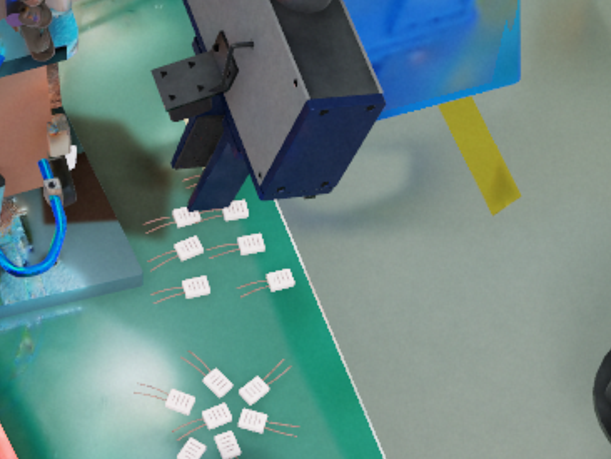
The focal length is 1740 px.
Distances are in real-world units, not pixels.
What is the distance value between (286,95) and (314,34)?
35 mm

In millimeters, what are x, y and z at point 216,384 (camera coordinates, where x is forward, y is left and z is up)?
(1006, 52, -90)

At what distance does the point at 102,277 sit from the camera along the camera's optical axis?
102.2cm

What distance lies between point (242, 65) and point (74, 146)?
0.146 metres

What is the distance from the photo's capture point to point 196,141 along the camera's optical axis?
1025 mm

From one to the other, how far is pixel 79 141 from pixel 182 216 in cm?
7.8

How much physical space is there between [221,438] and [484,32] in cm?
81.5

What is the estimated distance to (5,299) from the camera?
1.010 m

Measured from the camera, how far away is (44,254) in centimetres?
102.7

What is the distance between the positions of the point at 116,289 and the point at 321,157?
0.621 ft

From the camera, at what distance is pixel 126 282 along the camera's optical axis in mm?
1029

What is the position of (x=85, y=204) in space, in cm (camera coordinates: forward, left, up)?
(104.6, 13.1, 1.5)

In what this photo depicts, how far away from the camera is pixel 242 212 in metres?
1.064

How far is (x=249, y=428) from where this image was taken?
3.268ft

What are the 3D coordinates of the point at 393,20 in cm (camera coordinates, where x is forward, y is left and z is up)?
(164.9, -8.3, 19.7)

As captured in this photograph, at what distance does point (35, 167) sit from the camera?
1.026 m

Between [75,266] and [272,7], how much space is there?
0.224m

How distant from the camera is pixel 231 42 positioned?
93.3 cm
